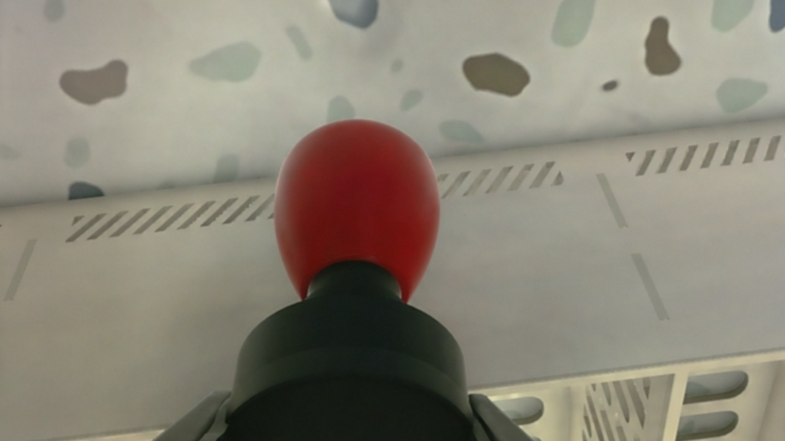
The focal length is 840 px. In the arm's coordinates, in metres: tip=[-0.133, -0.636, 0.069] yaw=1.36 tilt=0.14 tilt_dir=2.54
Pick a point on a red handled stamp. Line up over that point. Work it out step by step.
Red handled stamp: at (345, 187)
Going straight down, the gripper lands at: (348, 283)
Offset right in the picture: about -0.001 m
Offset up in the picture: about 0.012 m
Picture right, in the arm's axes = (cos(yaw), sin(yaw)) = (cos(1.36), sin(1.36)) = (0.209, 0.978)
Picture up, in the arm's axes = (-sin(yaw), cos(yaw)) = (-0.978, 0.209)
Move = offset right * picture right + offset up * picture up = -0.001 * (0.209, 0.978) + 0.012 * (-0.978, 0.209) = (-0.012, 0.002) m
New position = tip + move = (-0.133, -0.636) + (-0.012, 0.002) = (-0.145, -0.634) m
Distance to move = sqrt((-0.012)^2 + 0.002^2) = 0.012 m
Lined up to begin with (within 0.02 m)? 0.012 < 0.02, so yes
